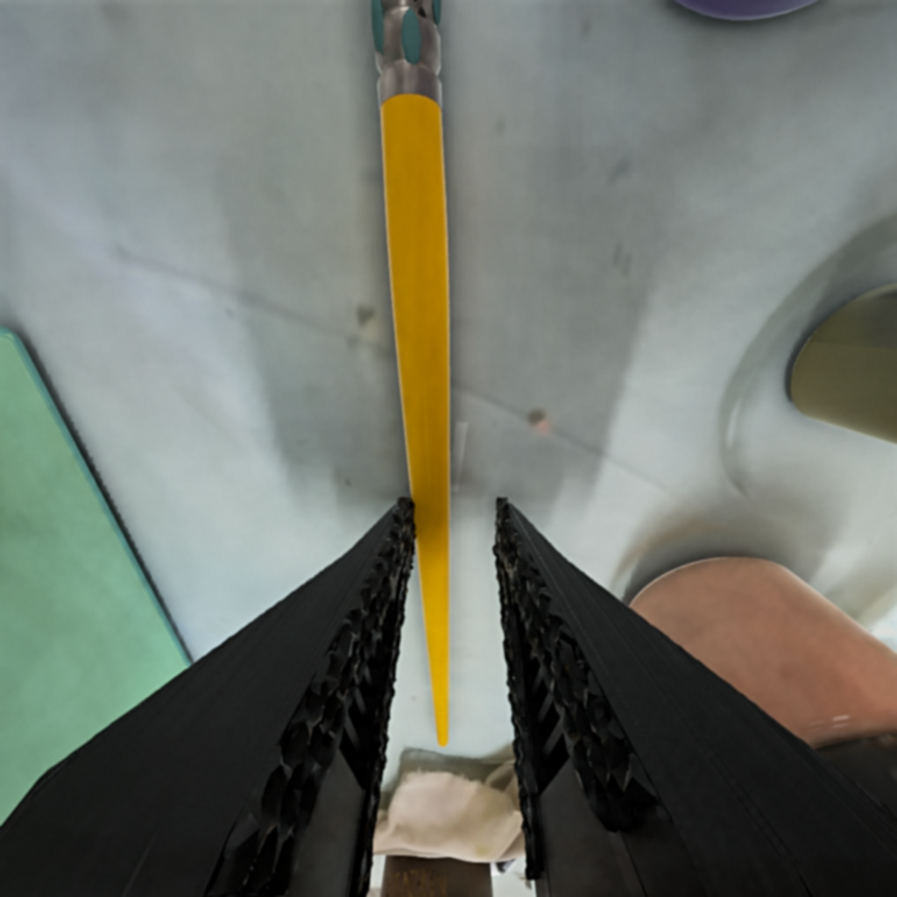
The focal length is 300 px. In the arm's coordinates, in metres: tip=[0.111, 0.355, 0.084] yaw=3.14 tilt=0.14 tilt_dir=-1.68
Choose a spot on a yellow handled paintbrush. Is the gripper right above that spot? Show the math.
Yellow handled paintbrush: at (394, 45)
Where the gripper would land: (454, 499)
Offset right in the picture: about -0.012 m
Offset up in the picture: about 0.102 m
Picture right, in the arm's axes = (cos(yaw), sin(yaw)) = (cos(3.14), sin(3.14)) = (-1.000, 0.002)
Picture up, in the arm's axes = (-sin(yaw), cos(yaw)) = (-0.002, -1.000)
Move = offset right * picture right + offset up * picture up = -0.012 * (-1.000, 0.002) + 0.102 * (-0.002, -1.000) = (0.012, -0.102) m
Goal = tip + move = (0.111, 0.355) + (0.012, -0.102) = (0.123, 0.253) m
Length of the move = sqrt(0.012^2 + (-0.102)^2) = 0.103 m
Lined up (within 0.02 m)? 0.103 >= 0.02, so no
